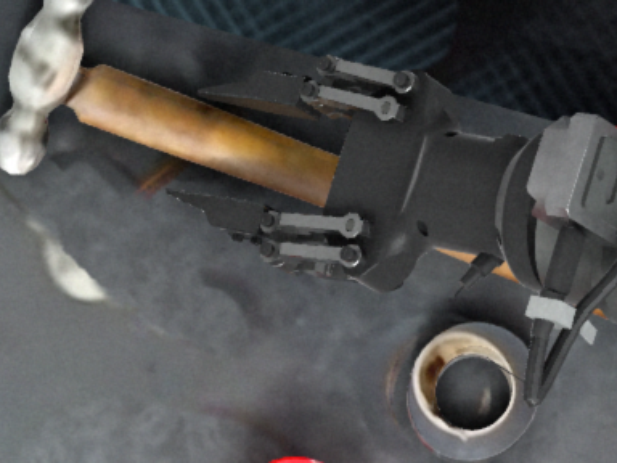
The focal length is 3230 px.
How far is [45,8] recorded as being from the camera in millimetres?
1429

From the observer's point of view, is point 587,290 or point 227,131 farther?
point 227,131

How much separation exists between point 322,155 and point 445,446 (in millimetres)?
139

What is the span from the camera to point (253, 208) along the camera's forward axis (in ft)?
4.543

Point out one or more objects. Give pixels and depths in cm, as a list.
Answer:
- grey tape roll [460, 444]: 140.4 cm
- ball peen hammer [57, 53]: 141.8 cm

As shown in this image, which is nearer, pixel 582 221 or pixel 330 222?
pixel 582 221

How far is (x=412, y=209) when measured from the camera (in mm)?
1331

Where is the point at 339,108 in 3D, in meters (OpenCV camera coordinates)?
(0.013, -0.053, 1.381)

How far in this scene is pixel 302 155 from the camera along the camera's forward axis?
55.97 inches

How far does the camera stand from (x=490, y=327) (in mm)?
1412

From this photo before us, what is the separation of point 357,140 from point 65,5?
0.509ft

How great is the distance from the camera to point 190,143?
1422 millimetres

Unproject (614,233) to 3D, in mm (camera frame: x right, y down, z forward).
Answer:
(118, 1, 1250)

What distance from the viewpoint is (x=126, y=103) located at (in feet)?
4.666

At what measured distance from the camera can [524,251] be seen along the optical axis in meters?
1.292

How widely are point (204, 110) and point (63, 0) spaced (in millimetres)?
79

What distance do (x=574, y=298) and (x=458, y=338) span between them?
5.01 inches

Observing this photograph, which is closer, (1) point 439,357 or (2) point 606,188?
(2) point 606,188
